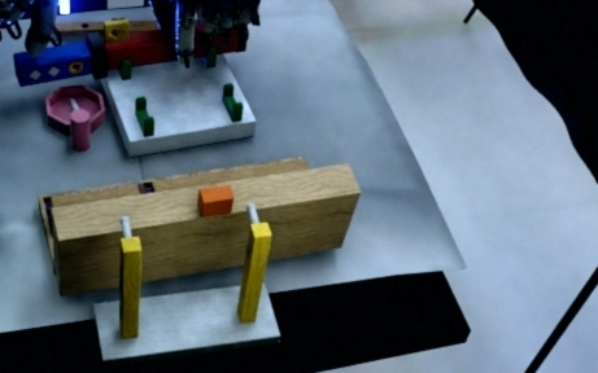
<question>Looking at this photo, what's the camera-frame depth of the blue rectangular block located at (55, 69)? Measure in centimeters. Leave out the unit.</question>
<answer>98.8</answer>
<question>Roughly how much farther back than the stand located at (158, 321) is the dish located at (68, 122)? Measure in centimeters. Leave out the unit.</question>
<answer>14.1</answer>
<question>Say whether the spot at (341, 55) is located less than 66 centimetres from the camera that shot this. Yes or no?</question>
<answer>no</answer>
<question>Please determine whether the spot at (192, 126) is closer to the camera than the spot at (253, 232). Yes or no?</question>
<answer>no</answer>
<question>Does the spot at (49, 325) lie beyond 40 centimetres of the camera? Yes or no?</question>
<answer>yes</answer>
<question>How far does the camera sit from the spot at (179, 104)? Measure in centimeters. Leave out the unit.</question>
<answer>101.4</answer>
